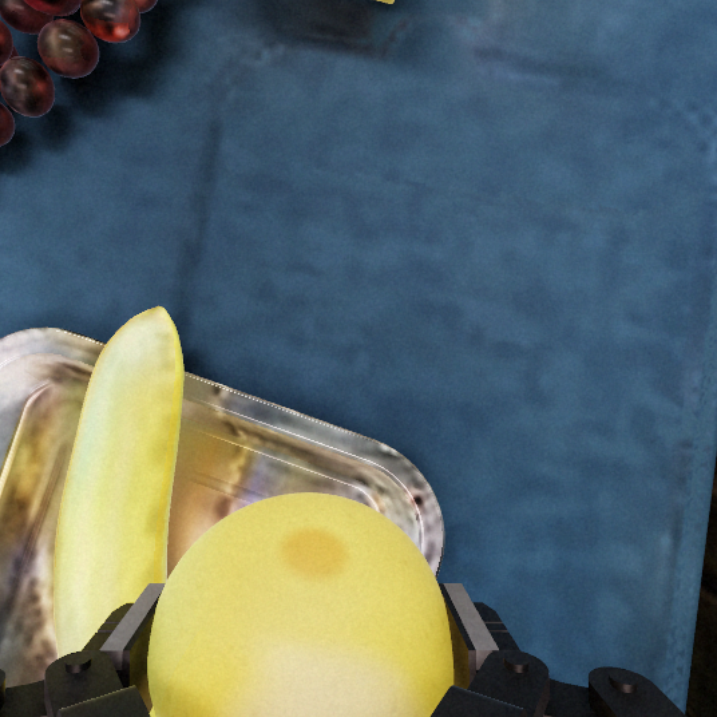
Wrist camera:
The yellow banana near [99, 486] has a depth from the camera of 0.178m.
The picture puts the spot at pixel [427, 24] at a depth of 0.218m.
Of the spot at pixel [290, 315] and the spot at pixel [27, 701], the lower depth value goes to the spot at pixel [27, 701].
Straight-line distance, the yellow banana near [99, 486] to the spot at pixel [273, 42]: 0.181m.
The real-world distance between the spot at pixel [613, 700] and the spot at pixel [30, 641] is approximately 0.206m.
